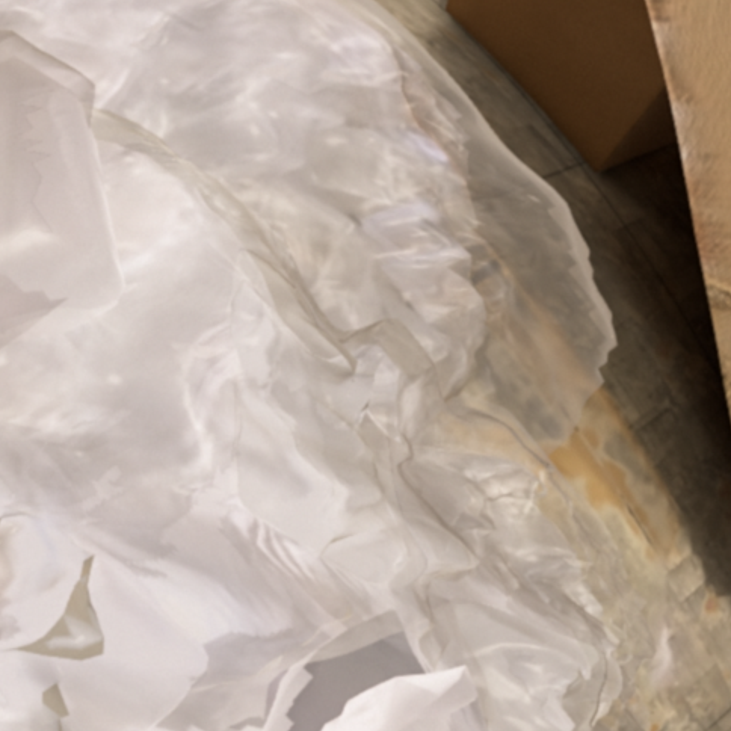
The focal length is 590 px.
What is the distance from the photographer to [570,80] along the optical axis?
0.570 m

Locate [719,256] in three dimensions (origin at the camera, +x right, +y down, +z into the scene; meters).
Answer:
(0.203, -0.075, 0.303)

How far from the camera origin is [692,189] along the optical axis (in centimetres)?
29.1

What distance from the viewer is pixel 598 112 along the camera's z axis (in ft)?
1.836

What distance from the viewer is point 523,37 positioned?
59.1 centimetres

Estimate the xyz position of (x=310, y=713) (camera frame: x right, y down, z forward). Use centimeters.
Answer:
(-2.9, 16.1, 24.1)

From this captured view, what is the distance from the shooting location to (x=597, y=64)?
521mm

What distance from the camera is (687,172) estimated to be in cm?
28.7

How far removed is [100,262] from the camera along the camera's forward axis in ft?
0.688

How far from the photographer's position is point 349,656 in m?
0.250

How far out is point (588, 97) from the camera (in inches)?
22.07

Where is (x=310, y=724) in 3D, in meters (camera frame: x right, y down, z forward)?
(-0.029, 0.166, 0.239)

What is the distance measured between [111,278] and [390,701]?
18.7 cm
